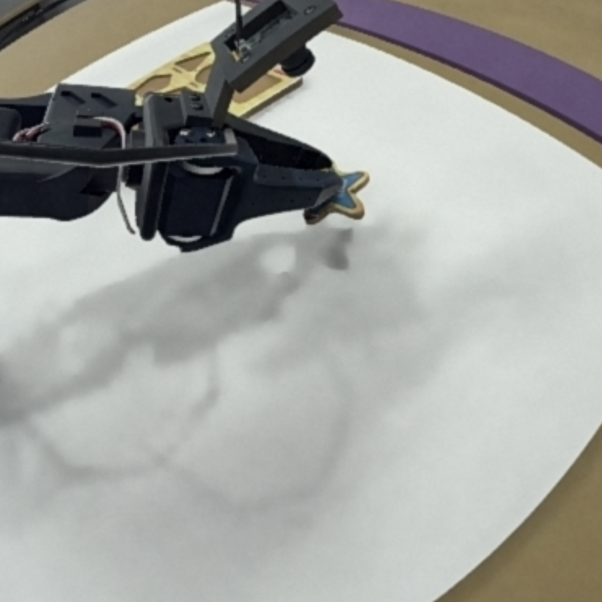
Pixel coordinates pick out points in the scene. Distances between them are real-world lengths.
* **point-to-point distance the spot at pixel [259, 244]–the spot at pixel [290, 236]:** 0.019 meters
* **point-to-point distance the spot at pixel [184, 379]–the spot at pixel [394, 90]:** 0.275 meters
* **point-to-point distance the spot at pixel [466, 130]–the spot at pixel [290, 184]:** 0.176 meters
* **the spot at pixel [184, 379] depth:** 0.198 meters
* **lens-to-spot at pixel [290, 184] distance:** 0.157 meters
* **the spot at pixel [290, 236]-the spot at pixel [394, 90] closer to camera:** the spot at pixel [290, 236]
